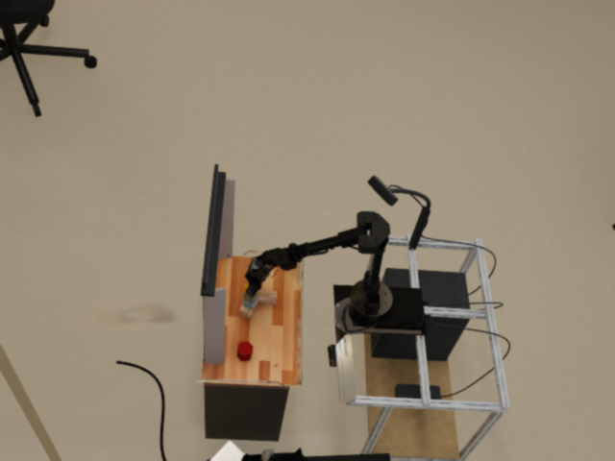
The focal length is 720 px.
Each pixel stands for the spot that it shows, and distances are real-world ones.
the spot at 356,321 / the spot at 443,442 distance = 0.56 m
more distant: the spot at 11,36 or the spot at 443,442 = The spot at 11,36
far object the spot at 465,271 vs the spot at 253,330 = The spot at 465,271
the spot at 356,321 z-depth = 1.95 m
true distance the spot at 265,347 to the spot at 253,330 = 0.06 m
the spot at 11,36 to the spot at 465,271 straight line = 2.13 m
